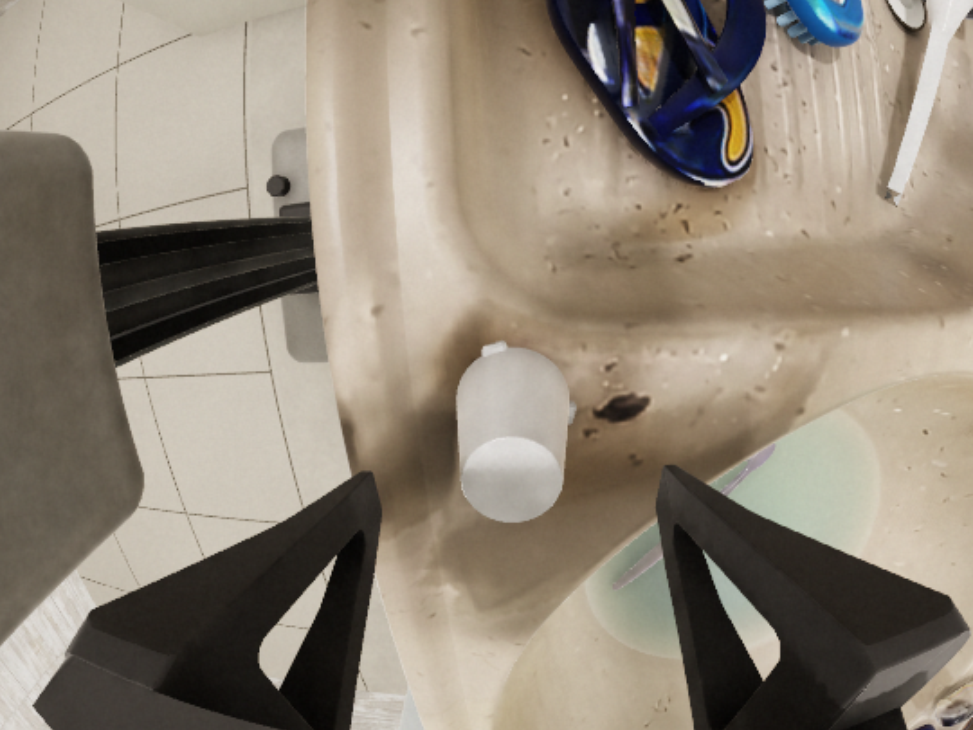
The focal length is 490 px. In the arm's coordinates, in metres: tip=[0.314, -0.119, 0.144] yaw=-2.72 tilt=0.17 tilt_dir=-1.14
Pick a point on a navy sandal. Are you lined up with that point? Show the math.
Navy sandal: at (656, 45)
Spot straight below the gripper: (517, 413)
Gap right in the image ≈ 0.060 m
Gap up in the image ≈ 0.137 m
Image right, in the arm's axes = (cos(yaw), sin(yaw)) = (cos(-2.72), sin(-2.72)) = (-0.912, -0.409)
Image up, in the arm's axes = (-sin(yaw), cos(yaw)) = (0.409, -0.912)
Move = gap right × image right + gap up × image up = 0.060 × (-0.912, -0.409) + 0.137 × (0.409, -0.912) = (0.001, -0.149) m
Goal = tip + move = (0.314, -0.119) + (0.001, -0.149) = (0.315, -0.268) m
Length of the move = √(0.001² + (-0.149)²) = 0.149 m
Lined up (within 0.02 m)? 0.149 ≥ 0.02, so no
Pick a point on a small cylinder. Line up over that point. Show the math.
Small cylinder: at (510, 390)
Spot straight below the gripper: (517, 413)
Gap right in the image ≈ -0.001 m
Gap up in the image ≈ 0.019 m
Image right, in the arm's axes = (cos(yaw), sin(yaw)) = (cos(-2.72), sin(-2.72)) = (-0.912, -0.409)
Image up, in the arm's axes = (-sin(yaw), cos(yaw)) = (0.409, -0.912)
Move = gap right × image right + gap up × image up = -0.001 × (-0.912, -0.409) + 0.019 × (0.409, -0.912) = (0.009, -0.017) m
Goal = tip + move = (0.314, -0.119) + (0.009, -0.017) = (0.323, -0.136) m
Length of the move = √(0.009² + (-0.017)²) = 0.019 m
Lined up before moving (within 0.02 m)? 0.019 < 0.02, so yes
